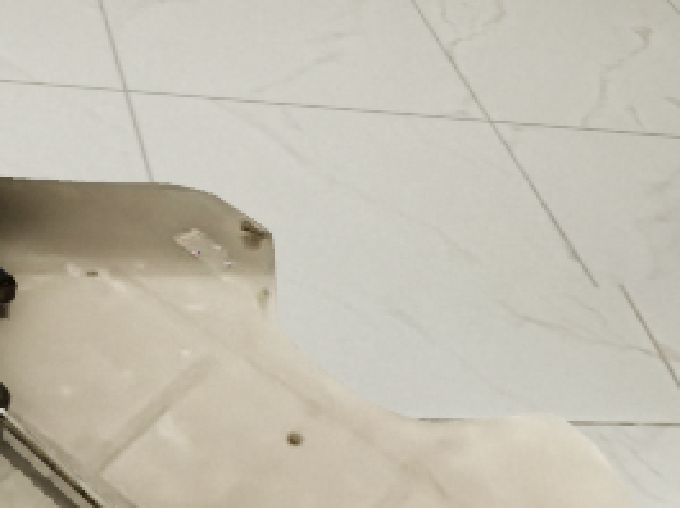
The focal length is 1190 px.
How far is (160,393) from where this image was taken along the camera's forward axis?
397mm

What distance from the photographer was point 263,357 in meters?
0.423

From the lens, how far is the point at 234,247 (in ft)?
1.516

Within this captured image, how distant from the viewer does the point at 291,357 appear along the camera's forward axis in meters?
0.427

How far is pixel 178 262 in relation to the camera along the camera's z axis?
0.446 m

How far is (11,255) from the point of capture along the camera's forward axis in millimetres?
424

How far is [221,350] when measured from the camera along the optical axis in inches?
16.53

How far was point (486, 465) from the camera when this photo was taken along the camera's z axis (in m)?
0.417

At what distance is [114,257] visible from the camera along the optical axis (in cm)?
43.8
